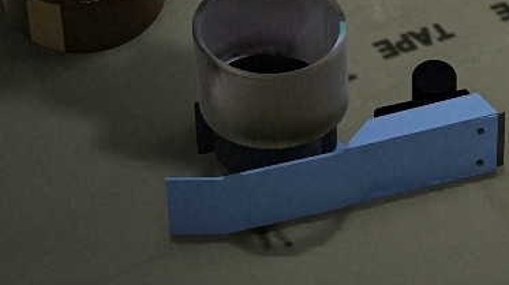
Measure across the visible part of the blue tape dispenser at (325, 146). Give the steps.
Real size ≈ 16.7 cm
Opposite edges: (222, 166), (504, 114)
Apparent size = √((504 - 222)² + (166 - 114)²) = 287 px
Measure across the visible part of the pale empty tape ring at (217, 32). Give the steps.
Real size ≈ 8.4 cm
Opposite edges: (195, 64), (347, 60)
Apparent size = √((347 - 195)² + (64 - 60)²) = 152 px
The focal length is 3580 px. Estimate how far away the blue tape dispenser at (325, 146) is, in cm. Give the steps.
Distance = focal length × real size / apparent size = 3580 × 16.7 / 287 = 208.3 cm
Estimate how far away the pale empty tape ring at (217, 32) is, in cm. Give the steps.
Distance = focal length × real size / apparent size = 3580 × 8.4 / 152 = 197.8 cm
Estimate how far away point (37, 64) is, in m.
2.125
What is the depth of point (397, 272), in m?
2.033
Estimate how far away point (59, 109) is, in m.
2.103
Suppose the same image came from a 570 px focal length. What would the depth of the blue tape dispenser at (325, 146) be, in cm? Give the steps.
Distance = focal length × real size / apparent size = 570 × 16.7 / 287 = 33.2 cm
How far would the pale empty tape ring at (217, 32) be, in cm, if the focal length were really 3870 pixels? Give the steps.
Distance = focal length × real size / apparent size = 3870 × 8.4 / 152 = 213.9 cm
